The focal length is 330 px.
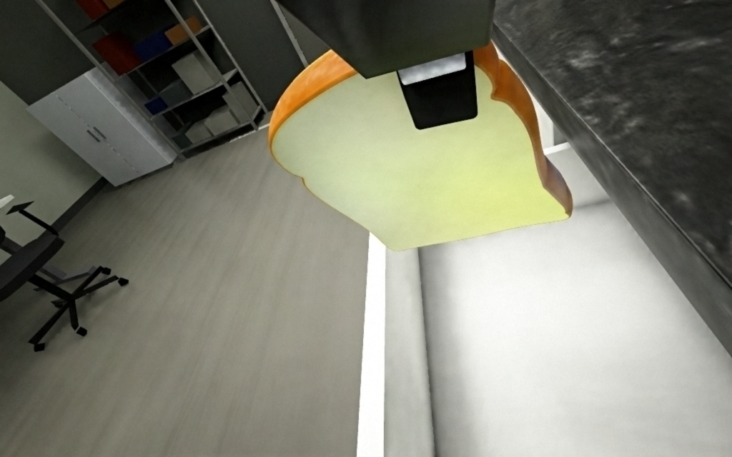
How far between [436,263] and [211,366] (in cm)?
136.3

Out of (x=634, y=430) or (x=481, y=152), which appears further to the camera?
(x=634, y=430)

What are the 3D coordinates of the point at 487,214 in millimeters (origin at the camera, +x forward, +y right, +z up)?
(174, 64, 7)

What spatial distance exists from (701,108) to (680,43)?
10.6 cm

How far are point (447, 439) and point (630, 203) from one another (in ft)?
0.84

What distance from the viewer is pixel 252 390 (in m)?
1.27

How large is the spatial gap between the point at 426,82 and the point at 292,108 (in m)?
0.05

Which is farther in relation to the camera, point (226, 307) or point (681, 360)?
point (226, 307)

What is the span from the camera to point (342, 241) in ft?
5.47

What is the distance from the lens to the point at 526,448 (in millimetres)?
287

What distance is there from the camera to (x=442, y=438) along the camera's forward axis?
1.042 ft

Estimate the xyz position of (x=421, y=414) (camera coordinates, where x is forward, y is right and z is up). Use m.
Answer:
(0.303, 0.051, -0.170)

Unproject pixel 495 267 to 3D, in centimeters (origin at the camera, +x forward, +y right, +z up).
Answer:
(42.2, 16.5, -5.0)

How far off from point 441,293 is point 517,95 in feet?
1.13

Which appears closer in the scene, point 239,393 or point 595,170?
point 595,170

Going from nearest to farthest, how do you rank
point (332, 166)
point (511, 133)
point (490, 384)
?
point (511, 133) < point (332, 166) < point (490, 384)

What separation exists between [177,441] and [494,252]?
1.42 m

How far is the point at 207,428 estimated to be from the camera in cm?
123.8

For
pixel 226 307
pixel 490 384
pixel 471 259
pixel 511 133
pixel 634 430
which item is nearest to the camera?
pixel 511 133

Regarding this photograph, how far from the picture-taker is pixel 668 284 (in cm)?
33.1

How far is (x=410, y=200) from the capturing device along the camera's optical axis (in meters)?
0.17

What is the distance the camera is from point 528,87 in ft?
1.37

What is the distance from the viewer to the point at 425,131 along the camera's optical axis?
12.3 cm
